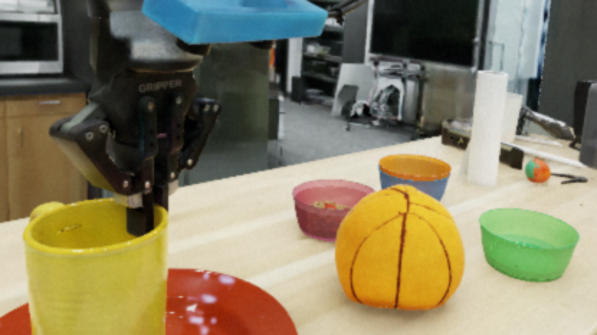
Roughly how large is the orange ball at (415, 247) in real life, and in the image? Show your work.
Real size ≈ 13.3 cm
Opposite edges: (335, 241), (464, 252)
Apparent size = √((464 − 335)² + (252 − 241)²) = 129 px
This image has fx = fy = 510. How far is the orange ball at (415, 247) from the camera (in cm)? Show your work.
Depth = focal length × real size ÷ apparent size = 510 × 13.3 ÷ 129 = 52.6 cm
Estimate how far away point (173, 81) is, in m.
0.373
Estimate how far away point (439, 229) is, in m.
0.509
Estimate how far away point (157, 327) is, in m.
0.354
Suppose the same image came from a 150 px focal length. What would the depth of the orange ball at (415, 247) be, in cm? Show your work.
Depth = focal length × real size ÷ apparent size = 150 × 13.3 ÷ 129 = 15.5 cm
